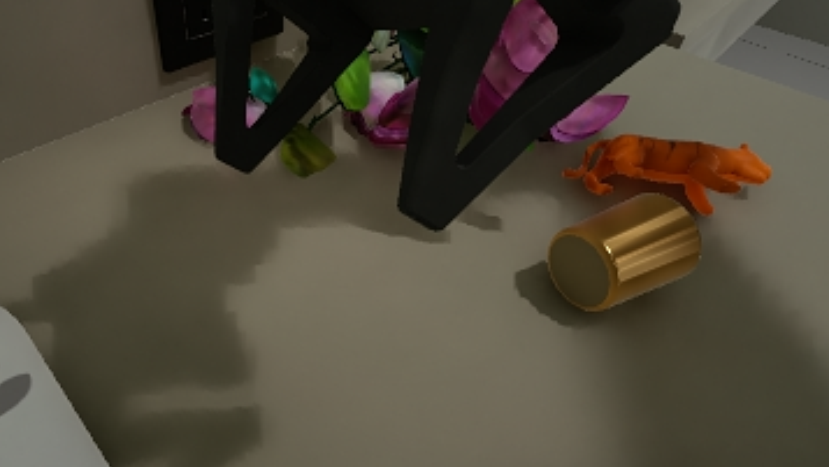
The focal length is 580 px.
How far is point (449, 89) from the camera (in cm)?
11.9
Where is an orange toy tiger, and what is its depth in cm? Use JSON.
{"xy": [693, 173], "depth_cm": 39.0}
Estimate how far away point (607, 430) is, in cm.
26.8
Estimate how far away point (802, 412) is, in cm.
28.3
